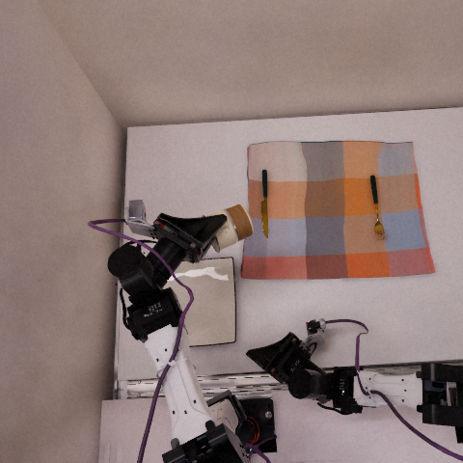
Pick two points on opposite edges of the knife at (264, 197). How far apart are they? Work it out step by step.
Real span ≈ 18.6 cm
Opposite edges: (264, 169), (264, 235)
Span in pixels = 235 − 169 = 66 px
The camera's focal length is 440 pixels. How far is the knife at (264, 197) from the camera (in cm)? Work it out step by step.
Distance from the camera = focal length × real span ÷ span in pixels = 440 × 18.6 ÷ 66 = 124.0 cm
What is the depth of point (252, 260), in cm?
114.6
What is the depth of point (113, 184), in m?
1.21
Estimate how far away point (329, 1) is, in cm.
91.3
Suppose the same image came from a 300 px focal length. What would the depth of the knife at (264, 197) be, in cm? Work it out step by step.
Distance from the camera = focal length × real span ÷ span in pixels = 300 × 18.6 ÷ 66 = 84.5 cm
